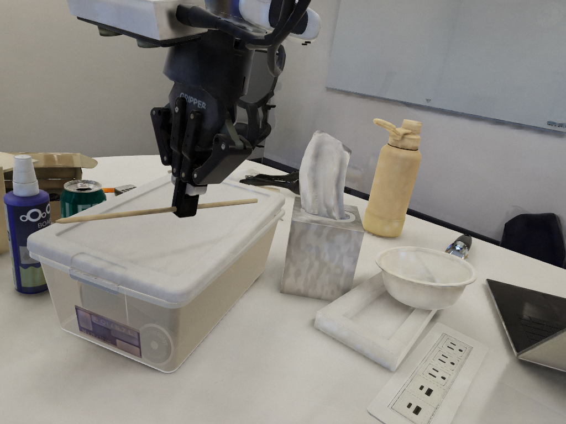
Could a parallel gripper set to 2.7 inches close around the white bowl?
no

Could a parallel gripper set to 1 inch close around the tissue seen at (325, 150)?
no

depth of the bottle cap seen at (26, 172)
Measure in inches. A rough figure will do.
20

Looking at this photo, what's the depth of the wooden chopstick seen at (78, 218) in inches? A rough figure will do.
13

